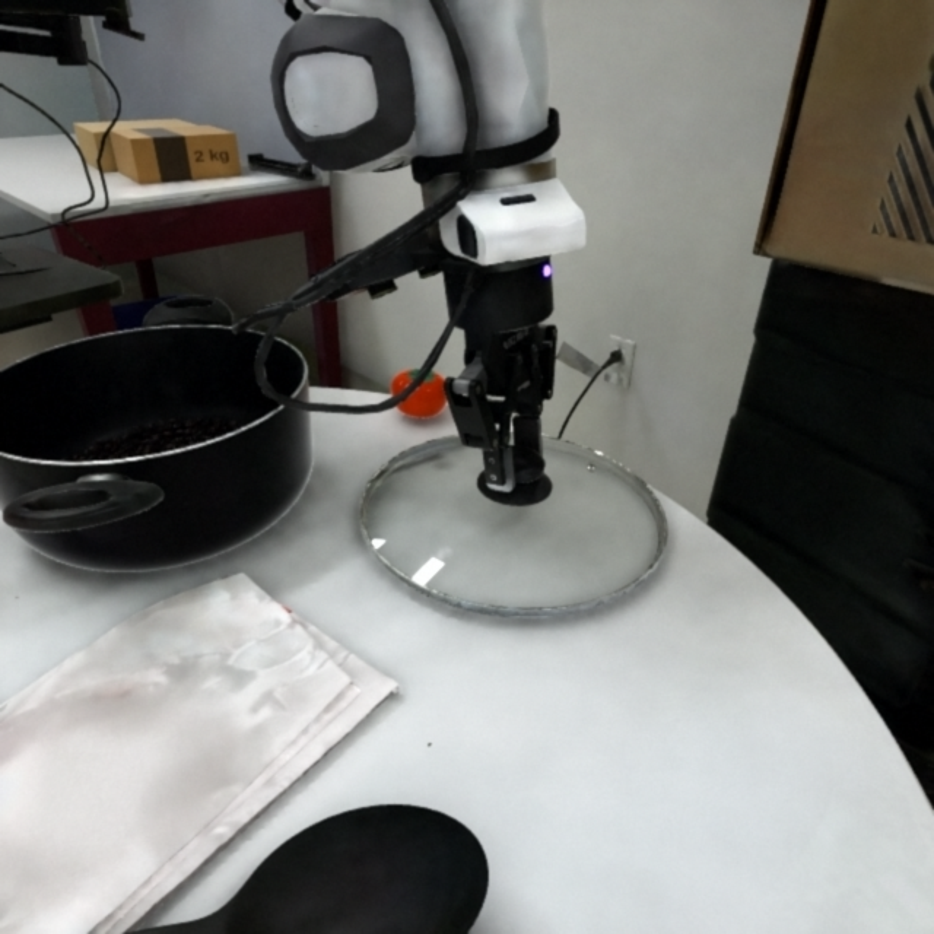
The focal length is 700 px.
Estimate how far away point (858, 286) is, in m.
0.539
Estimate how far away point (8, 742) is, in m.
0.375
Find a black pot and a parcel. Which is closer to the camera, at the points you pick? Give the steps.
Black pot: at (232, 504), depth: about 49.1 cm
Parcel: at (187, 148), depth: about 191.6 cm
Compare the depths: 49.1 < 191.6
Answer: black pot
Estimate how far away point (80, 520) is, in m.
0.375
